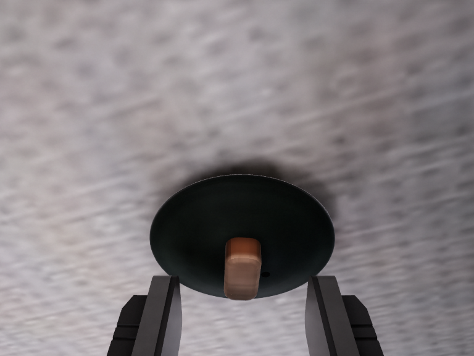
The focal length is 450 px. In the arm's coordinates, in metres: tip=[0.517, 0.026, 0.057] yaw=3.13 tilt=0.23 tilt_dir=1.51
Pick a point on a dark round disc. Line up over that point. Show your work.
Dark round disc: at (246, 248)
Going straight down, the gripper lands at: (244, 274)
Error right in the image ≈ 0.001 m
Error up in the image ≈ 0.007 m
Image right, in the arm's axes = (cos(yaw), sin(yaw)) = (cos(3.13), sin(3.13)) = (-1.000, 0.012)
Image up, in the arm's axes = (-sin(yaw), cos(yaw)) = (-0.012, -1.000)
Move = error right × image right + error up × image up = 0.001 × (-1.000, 0.012) + 0.007 × (-0.012, -1.000) = (-0.001, -0.007) m
New position = tip + move = (0.517, 0.026) + (-0.001, -0.007) = (0.516, 0.019) m
Length of the move = √((-0.001)² + (-0.007)²) = 0.007 m
Lined up already (within 0.02 m)? 0.007 < 0.02, so yes
